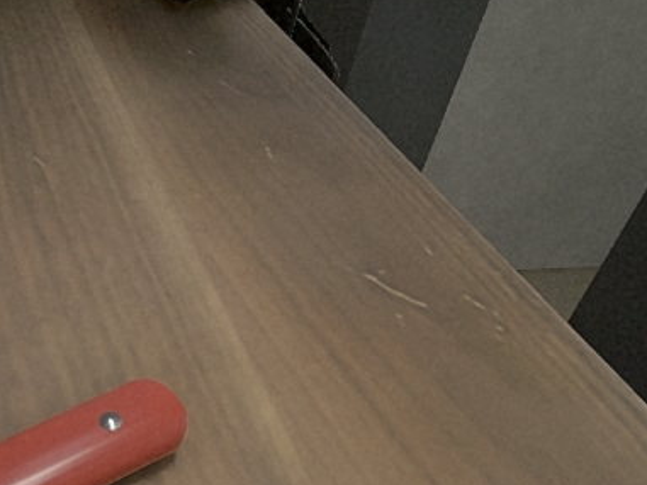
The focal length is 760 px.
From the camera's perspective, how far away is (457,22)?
0.809m

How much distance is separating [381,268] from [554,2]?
1491mm

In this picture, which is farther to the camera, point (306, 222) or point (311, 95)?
point (311, 95)

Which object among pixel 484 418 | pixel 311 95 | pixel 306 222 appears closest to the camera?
pixel 484 418

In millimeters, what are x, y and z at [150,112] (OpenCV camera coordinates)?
(-66, -49, 284)

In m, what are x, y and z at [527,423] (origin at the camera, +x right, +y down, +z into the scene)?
(0.051, 0.046, 0.195)

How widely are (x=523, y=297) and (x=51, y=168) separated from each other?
155 mm

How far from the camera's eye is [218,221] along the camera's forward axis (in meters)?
0.234

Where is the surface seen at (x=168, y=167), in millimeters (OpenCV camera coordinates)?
(-52, -26, 253)

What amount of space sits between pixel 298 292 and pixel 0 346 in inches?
3.23

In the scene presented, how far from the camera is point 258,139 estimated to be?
289mm

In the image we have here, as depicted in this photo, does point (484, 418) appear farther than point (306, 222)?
No

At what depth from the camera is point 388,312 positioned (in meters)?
0.218

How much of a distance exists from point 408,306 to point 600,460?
0.065 metres

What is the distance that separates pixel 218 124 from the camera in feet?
0.953

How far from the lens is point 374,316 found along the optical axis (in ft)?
0.706

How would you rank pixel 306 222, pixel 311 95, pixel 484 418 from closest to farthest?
1. pixel 484 418
2. pixel 306 222
3. pixel 311 95

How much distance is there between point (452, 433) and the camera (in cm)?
18.4

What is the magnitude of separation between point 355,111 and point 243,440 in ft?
0.672

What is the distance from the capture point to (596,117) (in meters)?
1.823

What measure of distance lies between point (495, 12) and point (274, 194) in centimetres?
138.7

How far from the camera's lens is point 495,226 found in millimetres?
1904
